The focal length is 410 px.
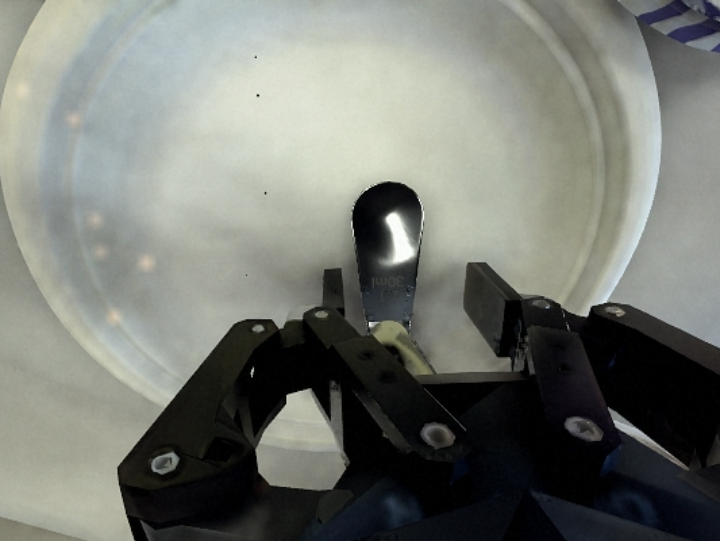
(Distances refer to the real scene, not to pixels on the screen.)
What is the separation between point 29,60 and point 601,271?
0.199 meters

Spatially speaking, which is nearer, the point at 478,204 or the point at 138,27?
the point at 138,27

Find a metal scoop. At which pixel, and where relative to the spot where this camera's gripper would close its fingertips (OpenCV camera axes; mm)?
[380, 249], offset (-9, -14, -9)

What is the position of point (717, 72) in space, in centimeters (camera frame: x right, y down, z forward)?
(12.4, -6.9, 15.1)

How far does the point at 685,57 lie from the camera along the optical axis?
5.78 inches

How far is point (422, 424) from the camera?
7.4 centimetres

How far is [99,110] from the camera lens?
0.119 metres

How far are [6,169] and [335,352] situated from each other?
118 mm

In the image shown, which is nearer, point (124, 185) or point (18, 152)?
point (18, 152)

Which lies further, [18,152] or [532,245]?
[532,245]

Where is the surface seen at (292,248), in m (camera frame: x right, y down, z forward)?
(-0.028, -0.009, 0.167)

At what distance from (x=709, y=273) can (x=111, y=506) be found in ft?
1.190

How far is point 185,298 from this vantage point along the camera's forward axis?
0.175m

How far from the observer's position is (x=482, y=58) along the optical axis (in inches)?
5.30

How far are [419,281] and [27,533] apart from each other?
308 millimetres

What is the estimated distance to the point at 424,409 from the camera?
78mm

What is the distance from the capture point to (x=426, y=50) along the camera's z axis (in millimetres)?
134

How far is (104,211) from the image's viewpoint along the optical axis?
14.3cm
